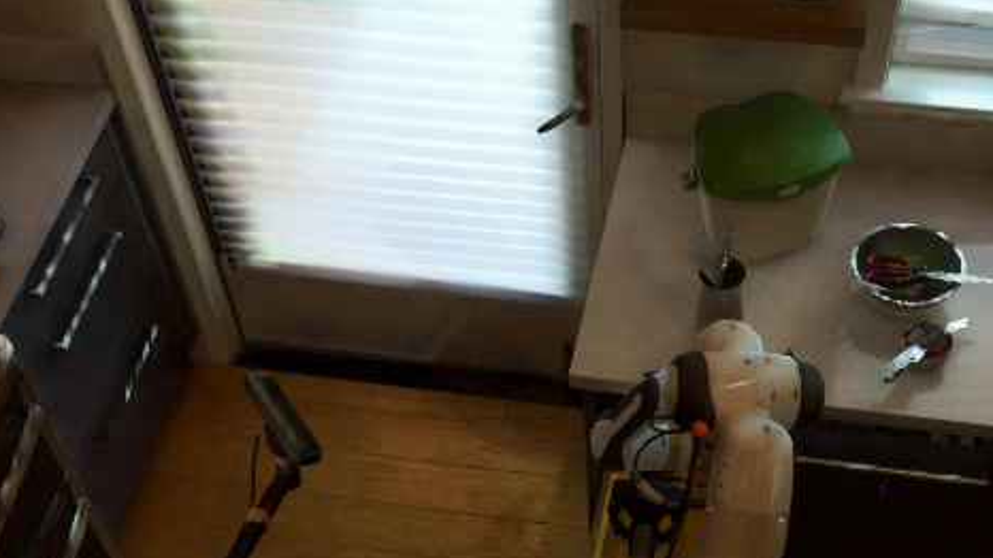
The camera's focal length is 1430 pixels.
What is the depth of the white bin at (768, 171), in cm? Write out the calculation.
Real size ~ 27.4 cm
Edges: (693, 145), (828, 204)
Apparent size = sqrt((828 - 693)**2 + (204 - 145)**2) = 147 px
Distance from the camera = focal length * real size / apparent size = 1430 * 27.4 / 147 = 266.5 cm
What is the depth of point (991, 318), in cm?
254.2
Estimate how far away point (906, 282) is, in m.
2.475
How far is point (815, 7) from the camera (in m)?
2.242
